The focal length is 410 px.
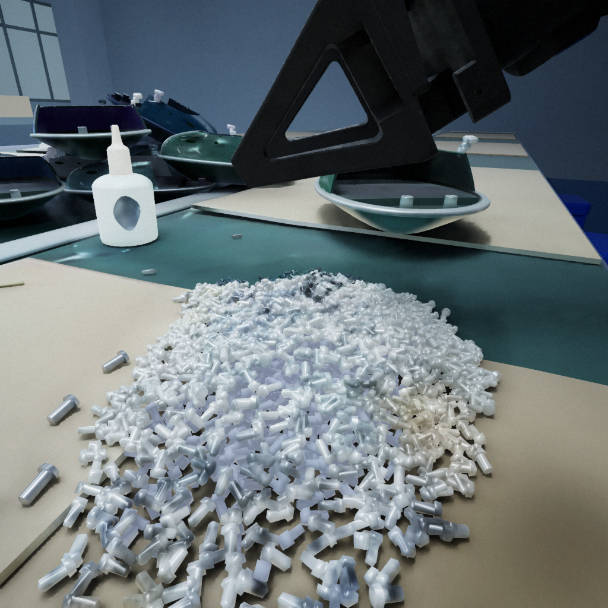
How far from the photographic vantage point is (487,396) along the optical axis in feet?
0.498

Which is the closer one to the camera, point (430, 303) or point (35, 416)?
point (35, 416)

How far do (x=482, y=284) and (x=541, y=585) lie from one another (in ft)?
0.659

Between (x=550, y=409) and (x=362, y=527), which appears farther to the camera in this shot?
(x=550, y=409)

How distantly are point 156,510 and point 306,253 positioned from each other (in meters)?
0.241

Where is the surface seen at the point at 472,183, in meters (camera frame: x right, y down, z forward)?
(0.148, -0.106, 0.362)

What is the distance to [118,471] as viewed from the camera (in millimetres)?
122

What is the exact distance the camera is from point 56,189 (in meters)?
0.506

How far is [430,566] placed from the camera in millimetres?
98

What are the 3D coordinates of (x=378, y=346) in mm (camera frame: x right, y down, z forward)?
(30, 17, 164)

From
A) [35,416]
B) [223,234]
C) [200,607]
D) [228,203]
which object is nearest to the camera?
[200,607]

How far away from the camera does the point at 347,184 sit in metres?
0.418

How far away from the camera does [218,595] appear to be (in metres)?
0.091

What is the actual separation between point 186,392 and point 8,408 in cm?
6.1

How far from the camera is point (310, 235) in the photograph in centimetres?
37.1

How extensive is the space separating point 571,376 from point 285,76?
0.551 ft

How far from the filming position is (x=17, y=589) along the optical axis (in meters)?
0.092
